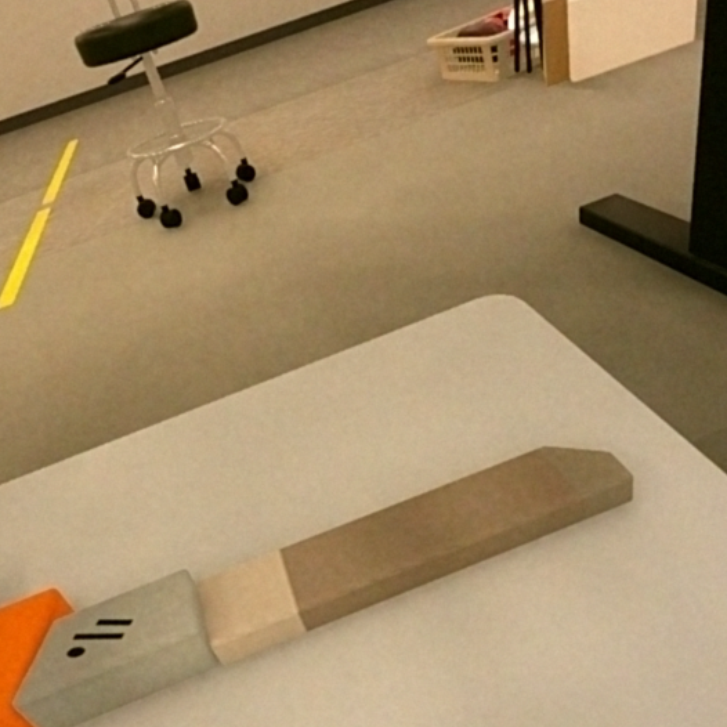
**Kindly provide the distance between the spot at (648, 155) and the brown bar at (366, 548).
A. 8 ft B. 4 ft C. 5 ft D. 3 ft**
B. 4 ft

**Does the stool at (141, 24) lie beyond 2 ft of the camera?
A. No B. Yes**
B. Yes

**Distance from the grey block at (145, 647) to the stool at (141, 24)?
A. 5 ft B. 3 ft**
A. 5 ft

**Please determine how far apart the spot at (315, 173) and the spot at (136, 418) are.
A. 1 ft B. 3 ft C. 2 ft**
B. 3 ft

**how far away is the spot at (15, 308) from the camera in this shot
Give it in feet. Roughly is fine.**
5 ft

